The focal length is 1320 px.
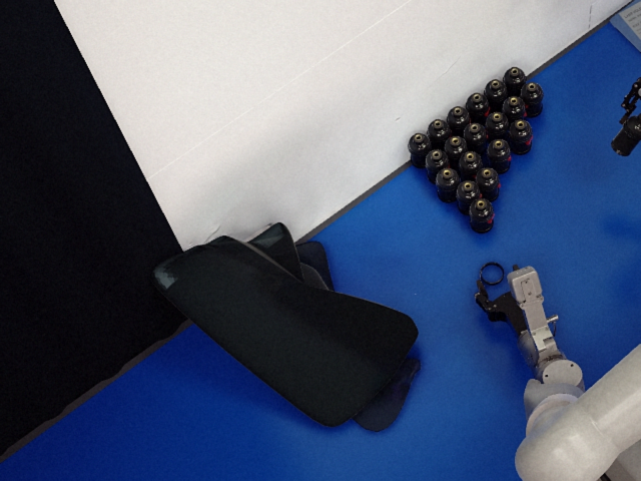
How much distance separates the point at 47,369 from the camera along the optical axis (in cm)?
210.2

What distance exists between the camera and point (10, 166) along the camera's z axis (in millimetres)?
1677

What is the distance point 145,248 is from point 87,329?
167 mm

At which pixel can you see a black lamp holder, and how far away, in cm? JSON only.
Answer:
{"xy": [473, 193], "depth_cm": 222.0}

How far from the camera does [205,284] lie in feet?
6.790

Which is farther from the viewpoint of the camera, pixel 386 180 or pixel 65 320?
pixel 386 180

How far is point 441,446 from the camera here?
210.1 cm

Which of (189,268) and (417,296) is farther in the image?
(417,296)

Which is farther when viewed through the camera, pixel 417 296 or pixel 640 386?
pixel 417 296

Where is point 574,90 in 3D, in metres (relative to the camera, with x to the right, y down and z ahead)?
(0.451, -0.266, 2.353)

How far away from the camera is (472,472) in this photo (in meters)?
2.077

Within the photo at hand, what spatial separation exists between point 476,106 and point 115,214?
0.721m

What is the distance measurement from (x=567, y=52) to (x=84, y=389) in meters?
1.042

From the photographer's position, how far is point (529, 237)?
2.240 metres

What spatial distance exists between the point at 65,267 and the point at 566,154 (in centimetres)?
90.3

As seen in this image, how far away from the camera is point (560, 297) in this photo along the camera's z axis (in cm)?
218.6

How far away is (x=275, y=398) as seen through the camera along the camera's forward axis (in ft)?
7.128

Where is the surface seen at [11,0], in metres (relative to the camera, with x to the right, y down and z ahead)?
(-0.341, -0.265, 1.461)
